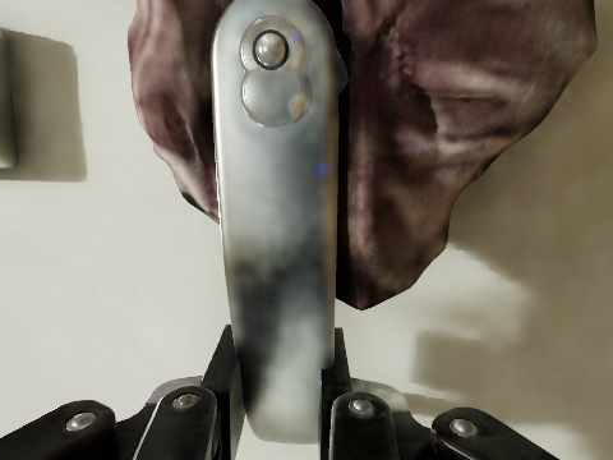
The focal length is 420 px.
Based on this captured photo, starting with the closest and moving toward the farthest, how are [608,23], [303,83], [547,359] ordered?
1. [303,83]
2. [608,23]
3. [547,359]

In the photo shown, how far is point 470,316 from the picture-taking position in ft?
0.518

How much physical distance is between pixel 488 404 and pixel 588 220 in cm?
7.8

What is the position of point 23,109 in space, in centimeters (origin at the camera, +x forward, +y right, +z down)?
(16.3, -10.9, -4.7)

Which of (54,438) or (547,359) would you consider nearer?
(54,438)

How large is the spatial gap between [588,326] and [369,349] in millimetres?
80

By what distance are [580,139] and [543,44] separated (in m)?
0.080

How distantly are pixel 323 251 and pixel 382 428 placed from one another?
3.8 centimetres

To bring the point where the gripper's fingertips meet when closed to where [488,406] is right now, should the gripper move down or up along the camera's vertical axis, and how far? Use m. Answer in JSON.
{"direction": "down", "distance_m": 0.030}

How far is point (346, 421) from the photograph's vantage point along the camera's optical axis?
7.9cm

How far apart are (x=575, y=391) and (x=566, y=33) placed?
0.447 feet

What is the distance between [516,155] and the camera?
147 mm

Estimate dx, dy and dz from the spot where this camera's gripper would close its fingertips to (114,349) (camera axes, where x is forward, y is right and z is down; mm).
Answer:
(46, -74, 11)

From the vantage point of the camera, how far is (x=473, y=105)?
0.087m

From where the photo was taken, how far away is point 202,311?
0.554 ft

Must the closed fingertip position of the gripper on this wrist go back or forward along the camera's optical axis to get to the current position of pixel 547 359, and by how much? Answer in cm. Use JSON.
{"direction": "forward", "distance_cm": 2.8}

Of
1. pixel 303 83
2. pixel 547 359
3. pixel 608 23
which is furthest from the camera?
pixel 547 359

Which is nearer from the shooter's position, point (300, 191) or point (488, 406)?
point (300, 191)

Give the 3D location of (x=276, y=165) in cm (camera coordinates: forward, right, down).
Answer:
(9.2, -0.7, -1.4)

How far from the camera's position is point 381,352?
0.538 feet

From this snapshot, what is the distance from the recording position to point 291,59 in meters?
0.088

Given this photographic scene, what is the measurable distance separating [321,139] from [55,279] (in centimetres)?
14.0

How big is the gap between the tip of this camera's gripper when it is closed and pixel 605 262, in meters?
0.118

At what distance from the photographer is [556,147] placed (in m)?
0.145

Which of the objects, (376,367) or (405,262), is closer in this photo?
(405,262)

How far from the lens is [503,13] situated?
7.7 centimetres

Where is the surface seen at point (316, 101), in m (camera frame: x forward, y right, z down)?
(0.090, 0.002, -0.028)
